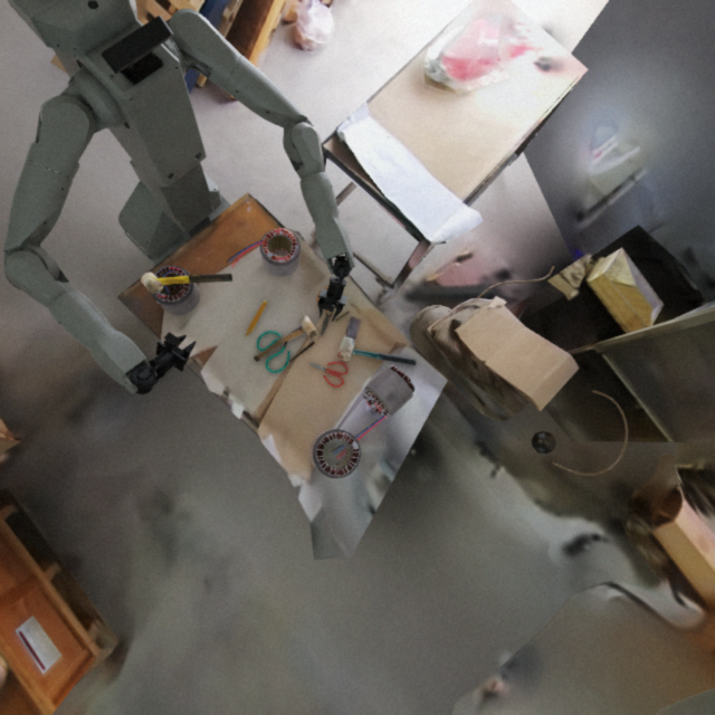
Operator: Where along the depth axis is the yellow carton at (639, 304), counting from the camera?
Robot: The range from the camera to the yellow carton at (639, 304) is 197 cm.
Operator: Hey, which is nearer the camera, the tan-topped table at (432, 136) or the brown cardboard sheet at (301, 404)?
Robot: In this photo, of the tan-topped table at (432, 136) and the brown cardboard sheet at (301, 404), the one closer to the camera is the brown cardboard sheet.
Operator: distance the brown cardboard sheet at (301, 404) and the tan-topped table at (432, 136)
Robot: The estimated distance from the tan-topped table at (432, 136) to the brown cardboard sheet at (301, 404) is 130 cm.
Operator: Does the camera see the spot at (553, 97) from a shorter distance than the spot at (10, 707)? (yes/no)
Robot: No.
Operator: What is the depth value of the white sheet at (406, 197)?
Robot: Measured from the camera, the white sheet at (406, 197) is 193 cm away.
